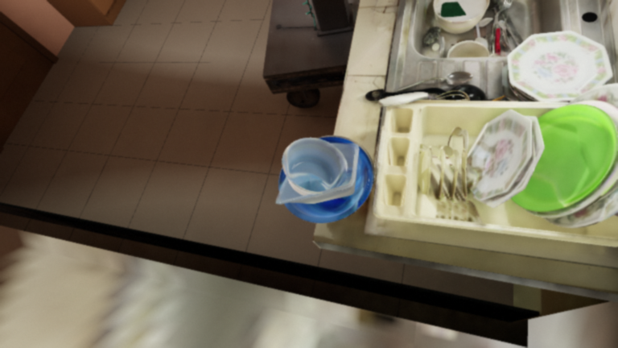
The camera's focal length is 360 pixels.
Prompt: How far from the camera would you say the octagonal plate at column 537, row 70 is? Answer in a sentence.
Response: I'd say 79.6 centimetres.

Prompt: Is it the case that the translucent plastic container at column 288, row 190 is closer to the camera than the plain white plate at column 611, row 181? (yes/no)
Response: no

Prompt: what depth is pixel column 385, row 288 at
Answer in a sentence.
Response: The depth is 134.8 centimetres.

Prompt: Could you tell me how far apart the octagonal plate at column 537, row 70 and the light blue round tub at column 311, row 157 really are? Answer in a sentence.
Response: That's roughly 53.8 centimetres.

